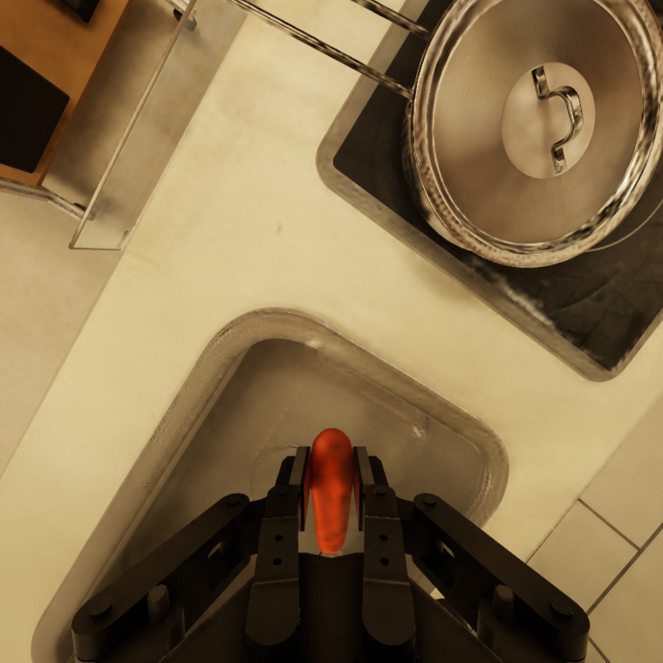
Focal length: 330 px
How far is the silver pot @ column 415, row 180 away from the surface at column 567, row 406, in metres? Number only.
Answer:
0.152
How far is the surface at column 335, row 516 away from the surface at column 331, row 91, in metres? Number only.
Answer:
0.200
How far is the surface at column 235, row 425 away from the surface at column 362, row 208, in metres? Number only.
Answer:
0.166
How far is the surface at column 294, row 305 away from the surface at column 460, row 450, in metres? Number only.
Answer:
0.143
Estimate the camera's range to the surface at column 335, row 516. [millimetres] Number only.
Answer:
175
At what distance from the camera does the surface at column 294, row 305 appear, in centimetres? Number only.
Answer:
14.9
